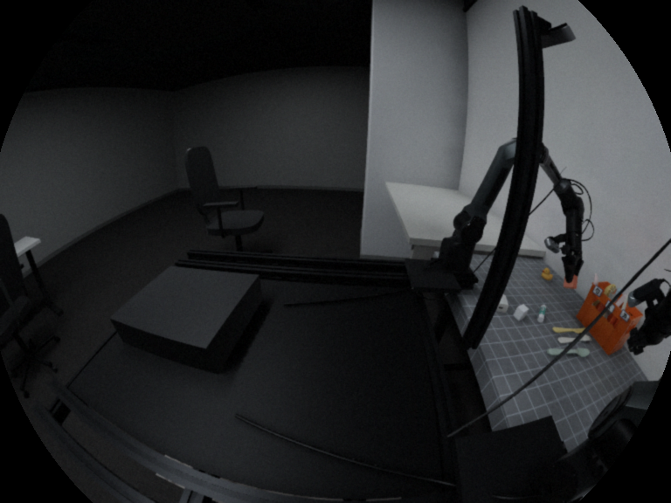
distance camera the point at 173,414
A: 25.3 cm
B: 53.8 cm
A
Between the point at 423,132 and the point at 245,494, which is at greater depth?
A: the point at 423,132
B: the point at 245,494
A
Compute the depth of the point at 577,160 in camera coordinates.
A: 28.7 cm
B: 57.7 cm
B
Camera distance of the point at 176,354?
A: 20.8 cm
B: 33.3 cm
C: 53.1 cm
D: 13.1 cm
B
